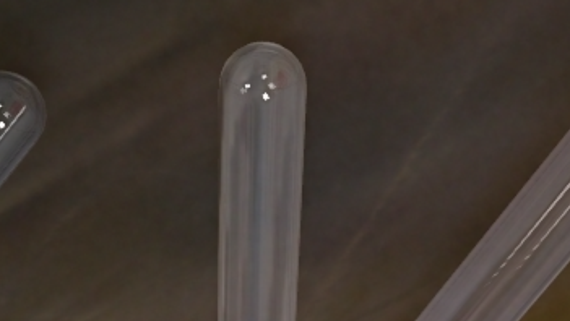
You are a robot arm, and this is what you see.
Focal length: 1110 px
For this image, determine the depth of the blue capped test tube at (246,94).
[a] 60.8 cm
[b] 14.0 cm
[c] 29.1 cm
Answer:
b
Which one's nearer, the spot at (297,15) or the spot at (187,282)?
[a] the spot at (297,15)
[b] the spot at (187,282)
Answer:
a
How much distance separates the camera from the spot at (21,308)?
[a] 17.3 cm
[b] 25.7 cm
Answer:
a
